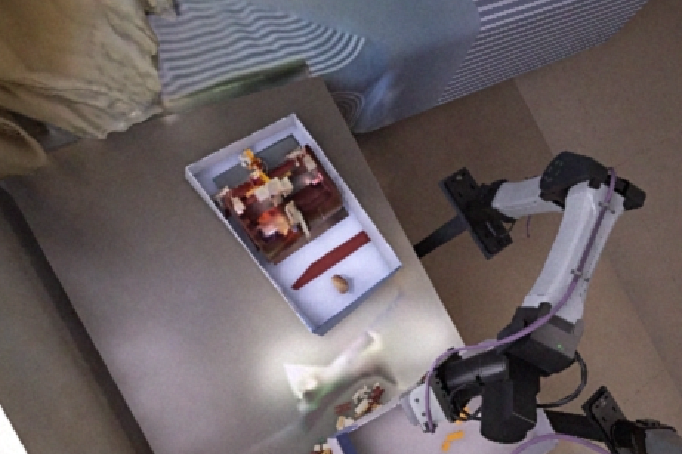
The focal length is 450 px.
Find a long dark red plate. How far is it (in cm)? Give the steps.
Location: (361, 241)
Edge pixels: (291, 285), (367, 235)
Size in pixels = sqrt((367 - 291)^2 + (285 - 235)^2) = 91 px
Actual size: about 18.7 cm
Distance from the camera = focal length * actual size / size in pixels = 450 * 18.7 / 91 = 92.5 cm
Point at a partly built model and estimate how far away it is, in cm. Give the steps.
Location: (289, 218)
Edge pixels: (244, 150), (309, 243)
Size in pixels = sqrt((309 - 244)^2 + (243 - 150)^2) = 113 px
Actual size: about 20.6 cm
Distance from the camera = focal length * actual size / size in pixels = 450 * 20.6 / 113 = 82.0 cm
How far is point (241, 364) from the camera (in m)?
0.82
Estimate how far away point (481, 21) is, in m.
1.18
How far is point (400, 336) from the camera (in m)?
0.92
